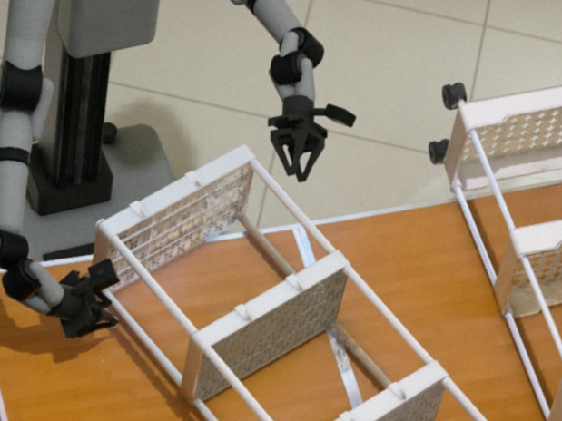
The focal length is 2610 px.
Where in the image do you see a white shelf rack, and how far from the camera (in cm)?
(501, 162), 482.3 cm

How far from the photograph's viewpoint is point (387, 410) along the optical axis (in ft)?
13.961

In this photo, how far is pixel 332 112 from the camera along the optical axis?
454.9 centimetres

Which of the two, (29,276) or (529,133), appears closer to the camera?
(29,276)

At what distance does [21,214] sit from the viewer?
437.9 centimetres

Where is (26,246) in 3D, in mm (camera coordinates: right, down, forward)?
(-425, 60, 4367)

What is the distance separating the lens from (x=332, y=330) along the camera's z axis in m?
4.552

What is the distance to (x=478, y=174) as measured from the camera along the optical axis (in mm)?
4803

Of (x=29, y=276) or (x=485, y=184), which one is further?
(x=485, y=184)

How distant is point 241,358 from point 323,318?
0.186 meters

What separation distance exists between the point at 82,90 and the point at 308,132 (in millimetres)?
643

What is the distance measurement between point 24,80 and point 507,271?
2.962ft

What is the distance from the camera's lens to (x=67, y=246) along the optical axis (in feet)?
17.363

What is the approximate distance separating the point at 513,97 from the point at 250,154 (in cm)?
50.3

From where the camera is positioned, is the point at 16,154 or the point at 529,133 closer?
the point at 16,154

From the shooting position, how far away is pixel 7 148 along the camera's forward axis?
4392 mm

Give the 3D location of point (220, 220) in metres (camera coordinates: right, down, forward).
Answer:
(-0.108, 0.017, 4.616)

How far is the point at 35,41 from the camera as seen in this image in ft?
14.403
